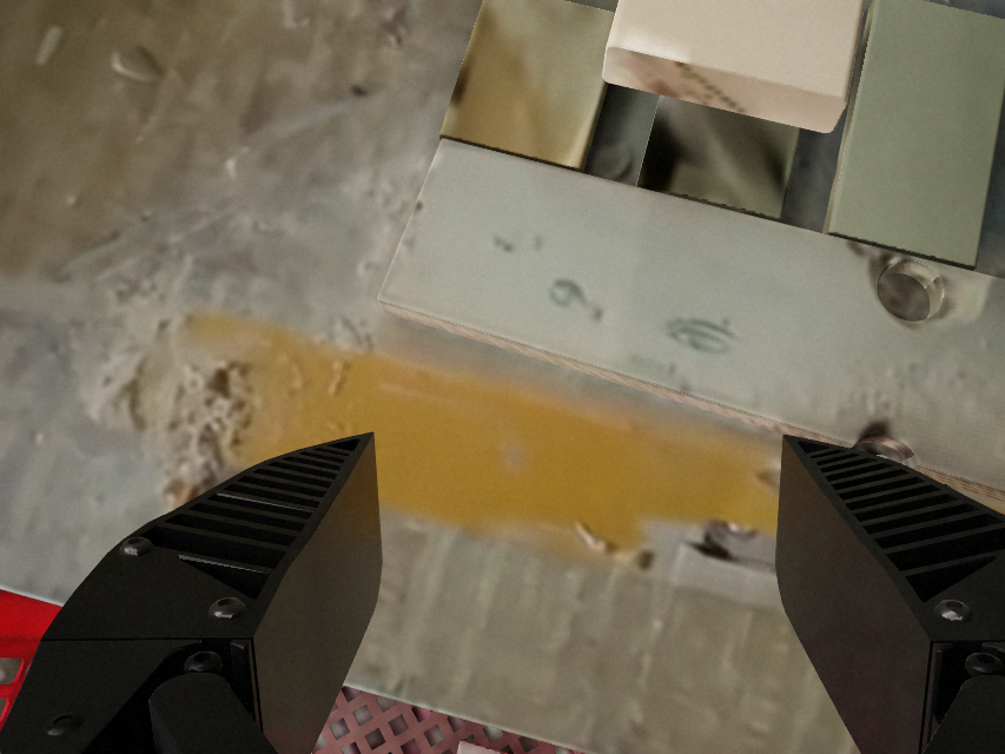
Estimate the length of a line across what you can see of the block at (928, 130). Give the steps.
Actual size: about 4.8 cm
Edge pixels: (847, 114), (996, 145)
Size in pixels = sqrt((996 - 847)^2 + (145 - 114)^2) = 152 px
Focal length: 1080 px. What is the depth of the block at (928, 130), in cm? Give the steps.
Depth = focal length * actual size / size in pixels = 1080 * 4.8 / 152 = 34.1 cm
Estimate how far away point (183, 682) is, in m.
0.103
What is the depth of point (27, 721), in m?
0.098
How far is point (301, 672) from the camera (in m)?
0.132
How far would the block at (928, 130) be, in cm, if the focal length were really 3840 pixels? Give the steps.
Depth = focal length * actual size / size in pixels = 3840 * 4.8 / 152 = 121.3 cm
